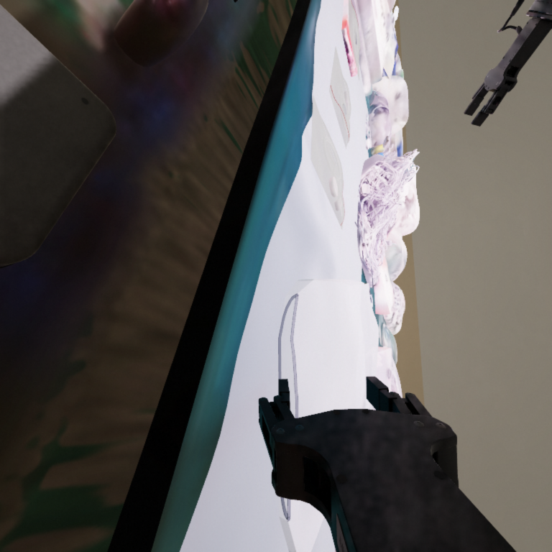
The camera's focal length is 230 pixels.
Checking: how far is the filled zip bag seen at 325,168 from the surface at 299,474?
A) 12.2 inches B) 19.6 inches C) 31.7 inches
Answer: A)
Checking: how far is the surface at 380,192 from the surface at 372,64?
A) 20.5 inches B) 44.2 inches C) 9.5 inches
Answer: A)
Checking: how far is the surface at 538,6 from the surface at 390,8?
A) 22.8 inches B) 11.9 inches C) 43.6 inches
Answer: A)
